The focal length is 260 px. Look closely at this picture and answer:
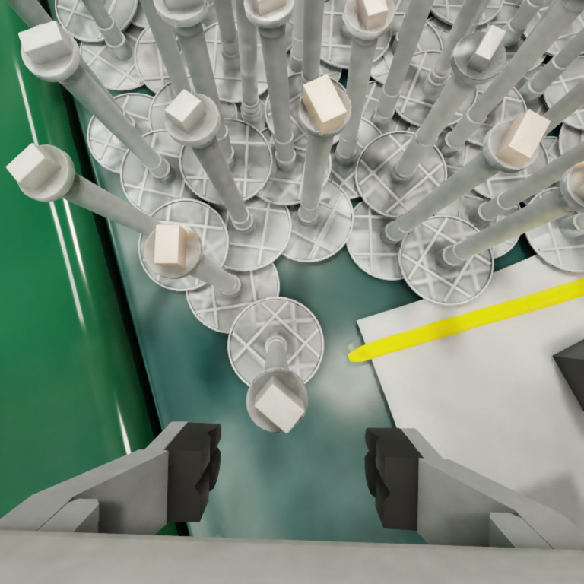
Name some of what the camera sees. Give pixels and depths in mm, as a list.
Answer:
- gray stand [271,369]: 116 mm

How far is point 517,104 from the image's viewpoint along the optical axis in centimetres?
28.6

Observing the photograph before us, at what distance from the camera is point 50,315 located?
0.784 ft

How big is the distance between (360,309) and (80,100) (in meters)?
0.267

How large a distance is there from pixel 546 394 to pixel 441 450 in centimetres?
12.1

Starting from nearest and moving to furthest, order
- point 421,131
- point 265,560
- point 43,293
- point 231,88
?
point 265,560, point 421,131, point 43,293, point 231,88

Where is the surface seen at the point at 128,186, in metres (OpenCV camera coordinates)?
(-0.173, -0.112, 0.271)

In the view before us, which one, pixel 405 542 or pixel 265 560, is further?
pixel 405 542

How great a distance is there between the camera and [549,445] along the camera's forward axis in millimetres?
249

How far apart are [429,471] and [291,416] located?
5.7 cm

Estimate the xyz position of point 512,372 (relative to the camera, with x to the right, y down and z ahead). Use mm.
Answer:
(220, 80, 256)

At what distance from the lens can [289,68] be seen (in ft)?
0.952

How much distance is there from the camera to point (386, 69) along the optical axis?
0.953 feet

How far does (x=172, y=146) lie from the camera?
10.72 inches

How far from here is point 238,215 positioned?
22.5 cm

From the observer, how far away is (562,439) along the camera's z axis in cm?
24.9

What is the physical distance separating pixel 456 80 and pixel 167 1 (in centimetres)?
16.1

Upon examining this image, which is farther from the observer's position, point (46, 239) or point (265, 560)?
point (46, 239)
